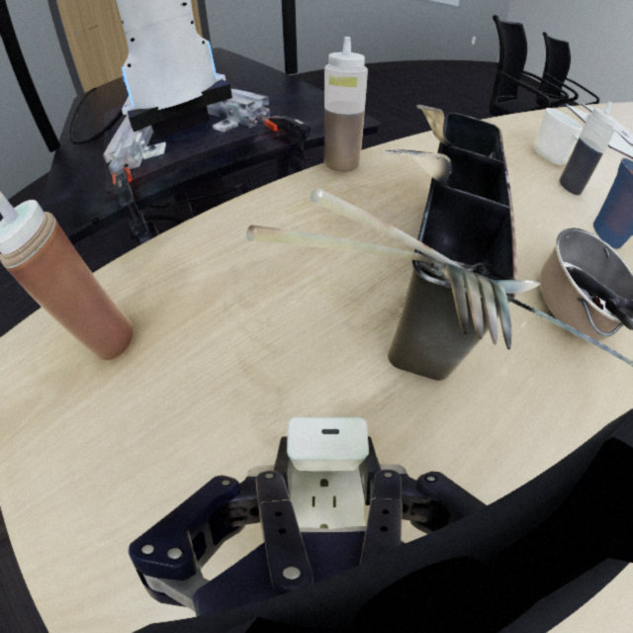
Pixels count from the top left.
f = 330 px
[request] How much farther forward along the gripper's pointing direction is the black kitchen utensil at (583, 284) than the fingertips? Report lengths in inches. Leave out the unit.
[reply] 4.1
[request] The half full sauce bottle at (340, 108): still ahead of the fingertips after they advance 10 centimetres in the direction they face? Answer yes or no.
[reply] Yes
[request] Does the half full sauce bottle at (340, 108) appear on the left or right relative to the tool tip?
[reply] right
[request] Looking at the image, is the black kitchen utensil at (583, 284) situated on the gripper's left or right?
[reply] right
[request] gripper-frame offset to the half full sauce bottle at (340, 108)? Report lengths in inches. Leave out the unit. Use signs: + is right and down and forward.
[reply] (0.9, -11.4, 7.3)
